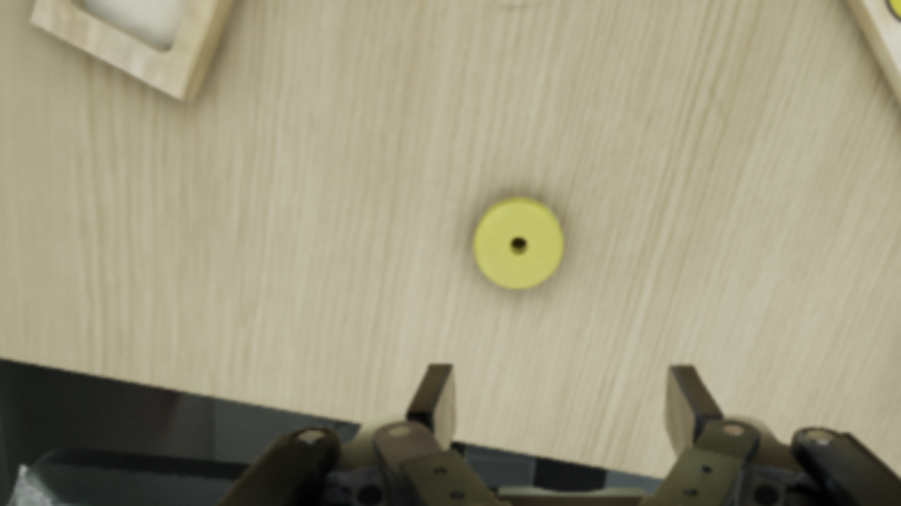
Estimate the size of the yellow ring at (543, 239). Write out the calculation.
Physical span ≈ 3.7 cm
Edge pixels: (517, 196), (517, 287)
Span in the image = 287 - 196 = 91 px
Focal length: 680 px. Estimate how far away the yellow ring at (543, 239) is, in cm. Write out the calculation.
Depth = focal length × physical span / span in the image = 680 × 3.7 / 91 = 27.6 cm
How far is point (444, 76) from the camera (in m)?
0.27
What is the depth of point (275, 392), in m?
0.31
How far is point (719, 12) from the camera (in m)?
0.26
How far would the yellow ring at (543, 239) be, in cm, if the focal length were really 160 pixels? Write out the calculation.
Depth = focal length × physical span / span in the image = 160 × 3.7 / 91 = 6.5 cm
